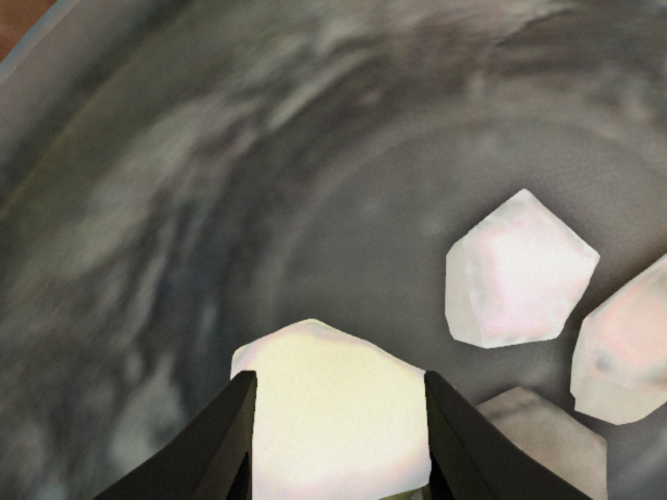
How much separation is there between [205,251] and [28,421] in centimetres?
5.2

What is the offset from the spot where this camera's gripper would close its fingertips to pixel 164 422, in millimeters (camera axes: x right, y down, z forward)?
(-40, 12, 24)

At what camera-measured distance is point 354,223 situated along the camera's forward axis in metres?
0.149

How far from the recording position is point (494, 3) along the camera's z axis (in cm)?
10.7

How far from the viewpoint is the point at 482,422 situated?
8.6cm

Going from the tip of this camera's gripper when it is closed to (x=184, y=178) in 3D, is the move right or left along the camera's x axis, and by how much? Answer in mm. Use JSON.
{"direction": "left", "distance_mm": 27}

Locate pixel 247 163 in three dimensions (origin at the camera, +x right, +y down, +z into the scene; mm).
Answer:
(-18, -18, 124)

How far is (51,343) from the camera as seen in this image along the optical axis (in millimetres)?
94

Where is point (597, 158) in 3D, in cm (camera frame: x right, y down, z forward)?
(6.4, -2.2, 14.4)

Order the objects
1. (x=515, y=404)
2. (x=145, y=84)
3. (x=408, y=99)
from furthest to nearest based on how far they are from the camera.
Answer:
(x=515, y=404) → (x=408, y=99) → (x=145, y=84)

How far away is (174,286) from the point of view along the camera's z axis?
0.129 metres

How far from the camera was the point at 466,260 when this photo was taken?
0.144m

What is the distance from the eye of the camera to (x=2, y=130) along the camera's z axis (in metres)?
0.048

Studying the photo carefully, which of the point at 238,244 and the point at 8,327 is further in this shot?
the point at 238,244

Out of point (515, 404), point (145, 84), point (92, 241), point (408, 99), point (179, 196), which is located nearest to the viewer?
point (145, 84)

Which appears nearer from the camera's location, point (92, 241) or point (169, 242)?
point (92, 241)

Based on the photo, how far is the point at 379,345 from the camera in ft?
0.524

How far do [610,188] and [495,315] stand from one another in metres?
0.043

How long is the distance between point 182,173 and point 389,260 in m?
0.064

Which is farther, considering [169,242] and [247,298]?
[247,298]

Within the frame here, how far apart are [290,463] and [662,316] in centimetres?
9.1

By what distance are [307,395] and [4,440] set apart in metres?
0.048

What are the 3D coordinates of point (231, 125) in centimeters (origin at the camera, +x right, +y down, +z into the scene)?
(-1.8, -2.2, 10.5)

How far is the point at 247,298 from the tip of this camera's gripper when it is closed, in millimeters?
48

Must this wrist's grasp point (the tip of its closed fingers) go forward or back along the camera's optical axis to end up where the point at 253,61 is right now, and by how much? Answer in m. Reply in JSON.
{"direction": "back", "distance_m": 0.026}

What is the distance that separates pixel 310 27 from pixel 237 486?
74 mm

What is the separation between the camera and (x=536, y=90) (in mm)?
137
